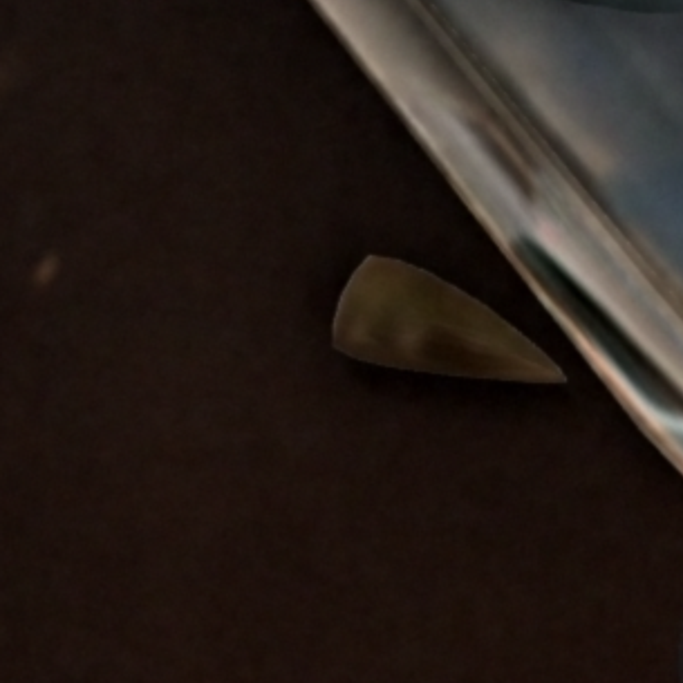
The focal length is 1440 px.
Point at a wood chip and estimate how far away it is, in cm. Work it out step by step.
Position in the image: (437, 321)
Endpoints: (340, 300), (539, 350)
Span in the image = √((539 - 340)² + (350 - 300)²) = 205 px
Physical span ≈ 3.2 cm
Distance from the camera = focal length × physical span / span in the image = 1440 × 3.2 / 205 = 22.5 cm
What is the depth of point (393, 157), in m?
0.242
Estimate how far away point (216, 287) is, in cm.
24.1
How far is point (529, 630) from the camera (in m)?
0.214
